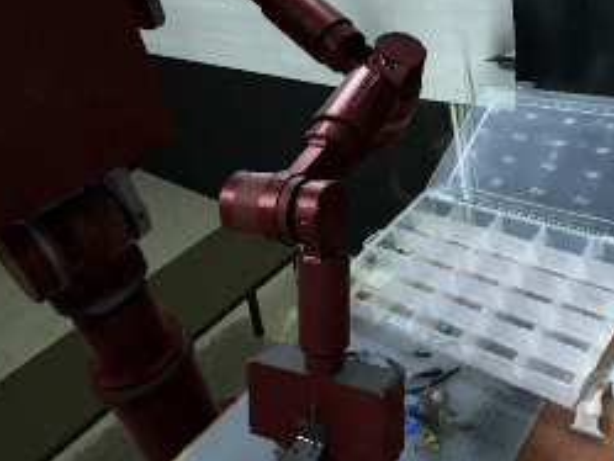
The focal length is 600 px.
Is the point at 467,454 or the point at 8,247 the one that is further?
the point at 8,247

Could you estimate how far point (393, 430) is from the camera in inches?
21.18

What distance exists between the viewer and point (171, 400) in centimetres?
93.7

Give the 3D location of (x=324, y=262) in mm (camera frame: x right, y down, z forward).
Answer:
(18, 25, 518)

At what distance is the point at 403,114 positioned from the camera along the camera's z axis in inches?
29.16

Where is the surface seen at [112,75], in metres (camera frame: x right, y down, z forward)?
(-0.217, -0.181, 0.708)

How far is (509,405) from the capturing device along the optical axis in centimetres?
65.6

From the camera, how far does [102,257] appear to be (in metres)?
0.803

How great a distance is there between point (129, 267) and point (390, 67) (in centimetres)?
43.1

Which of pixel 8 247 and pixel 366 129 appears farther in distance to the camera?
pixel 8 247

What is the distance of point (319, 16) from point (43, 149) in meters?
0.363

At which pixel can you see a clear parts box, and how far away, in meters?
(558,198), 0.824 meters

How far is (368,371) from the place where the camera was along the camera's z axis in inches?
21.78

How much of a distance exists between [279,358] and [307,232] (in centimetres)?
13.9

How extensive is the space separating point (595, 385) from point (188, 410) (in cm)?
59.0

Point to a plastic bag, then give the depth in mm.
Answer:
(590,415), 600 mm

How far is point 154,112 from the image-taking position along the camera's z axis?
0.757 m

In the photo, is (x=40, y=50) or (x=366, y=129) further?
(x=40, y=50)

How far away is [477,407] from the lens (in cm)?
66.4
